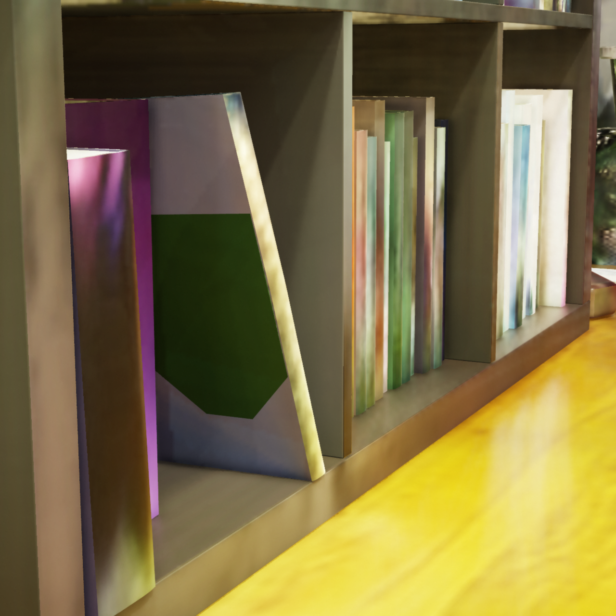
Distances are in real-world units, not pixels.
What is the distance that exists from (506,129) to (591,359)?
0.966ft

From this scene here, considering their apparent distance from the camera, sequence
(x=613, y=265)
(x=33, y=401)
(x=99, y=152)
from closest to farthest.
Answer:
(x=33, y=401), (x=99, y=152), (x=613, y=265)

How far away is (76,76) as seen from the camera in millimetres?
1048

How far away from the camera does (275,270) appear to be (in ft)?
2.87

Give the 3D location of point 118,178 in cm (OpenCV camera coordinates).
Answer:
(-10.2, -7.0, 70.5)

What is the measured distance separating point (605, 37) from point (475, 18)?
155.0 centimetres

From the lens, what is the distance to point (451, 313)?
4.324 feet

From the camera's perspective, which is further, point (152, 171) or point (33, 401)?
point (152, 171)

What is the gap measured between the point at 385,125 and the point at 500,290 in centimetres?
32.2

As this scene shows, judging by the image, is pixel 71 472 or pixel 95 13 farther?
pixel 95 13

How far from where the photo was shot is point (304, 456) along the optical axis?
0.94 m

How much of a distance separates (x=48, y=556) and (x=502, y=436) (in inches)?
24.01

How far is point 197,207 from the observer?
861 millimetres

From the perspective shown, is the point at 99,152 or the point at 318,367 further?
the point at 318,367

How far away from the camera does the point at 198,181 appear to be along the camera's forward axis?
850mm

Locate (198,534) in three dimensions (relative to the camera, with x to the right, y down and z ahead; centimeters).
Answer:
(-7.0, 14.6, 84.2)

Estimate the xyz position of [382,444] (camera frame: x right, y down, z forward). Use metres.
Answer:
(0.061, 0.112, 1.063)

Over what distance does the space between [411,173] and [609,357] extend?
0.43m

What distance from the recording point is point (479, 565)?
892mm

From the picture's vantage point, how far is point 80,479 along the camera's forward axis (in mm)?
698

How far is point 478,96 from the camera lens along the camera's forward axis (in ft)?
4.16

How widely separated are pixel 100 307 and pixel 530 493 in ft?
1.54

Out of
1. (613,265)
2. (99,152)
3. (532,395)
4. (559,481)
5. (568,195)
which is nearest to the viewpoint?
(99,152)
